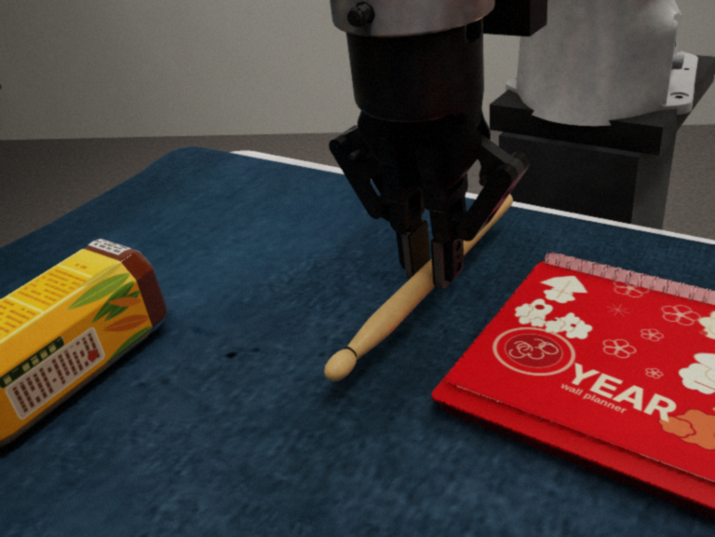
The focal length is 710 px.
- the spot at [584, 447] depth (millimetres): 358
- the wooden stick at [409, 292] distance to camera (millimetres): 453
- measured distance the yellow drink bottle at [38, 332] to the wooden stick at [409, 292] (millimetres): 225
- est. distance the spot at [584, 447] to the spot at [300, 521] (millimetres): 148
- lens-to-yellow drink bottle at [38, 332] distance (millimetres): 415
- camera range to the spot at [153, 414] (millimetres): 433
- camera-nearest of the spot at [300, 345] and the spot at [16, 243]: spot at [300, 345]
